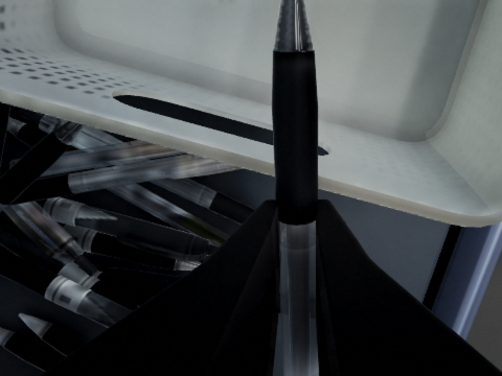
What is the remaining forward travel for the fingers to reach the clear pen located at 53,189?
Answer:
~78 mm
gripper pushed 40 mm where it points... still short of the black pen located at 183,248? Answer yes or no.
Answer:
yes
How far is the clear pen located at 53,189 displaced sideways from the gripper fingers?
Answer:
left by 106 mm
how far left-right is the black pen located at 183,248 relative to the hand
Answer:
left by 55 mm
